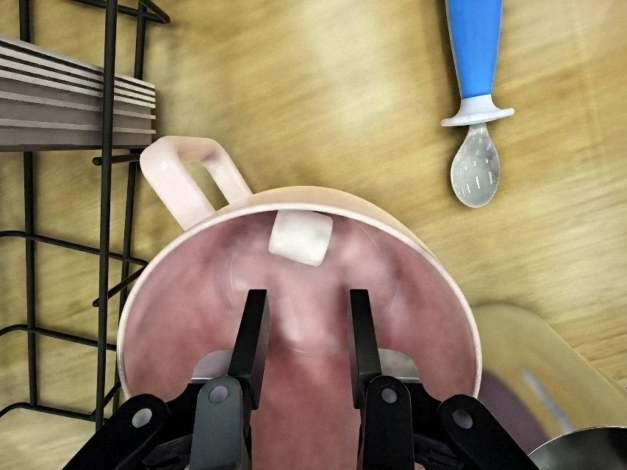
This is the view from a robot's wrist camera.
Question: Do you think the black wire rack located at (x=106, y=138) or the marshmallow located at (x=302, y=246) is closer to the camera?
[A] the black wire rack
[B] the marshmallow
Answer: A

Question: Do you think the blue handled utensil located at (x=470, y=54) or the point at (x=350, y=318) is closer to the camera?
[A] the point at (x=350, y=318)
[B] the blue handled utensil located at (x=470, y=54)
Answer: A

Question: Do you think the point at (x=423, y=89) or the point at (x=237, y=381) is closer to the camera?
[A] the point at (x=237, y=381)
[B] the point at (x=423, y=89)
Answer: A

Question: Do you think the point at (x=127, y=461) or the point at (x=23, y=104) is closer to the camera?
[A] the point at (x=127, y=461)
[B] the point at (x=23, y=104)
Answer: A

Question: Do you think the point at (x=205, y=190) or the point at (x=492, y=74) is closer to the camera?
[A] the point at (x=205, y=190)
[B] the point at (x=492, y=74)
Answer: B

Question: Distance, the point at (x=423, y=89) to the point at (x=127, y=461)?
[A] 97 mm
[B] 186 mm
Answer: B

